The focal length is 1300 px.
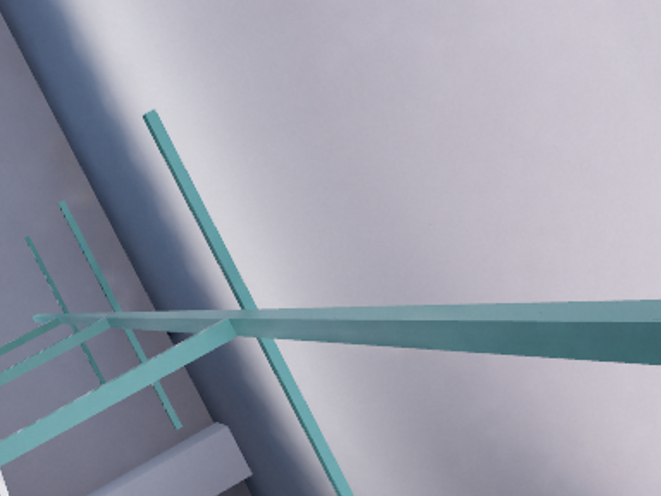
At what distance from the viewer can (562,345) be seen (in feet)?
3.812

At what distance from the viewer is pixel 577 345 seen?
1.133 meters

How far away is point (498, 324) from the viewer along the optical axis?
1.271 m

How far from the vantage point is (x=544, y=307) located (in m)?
1.224

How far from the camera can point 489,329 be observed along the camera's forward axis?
1.298m
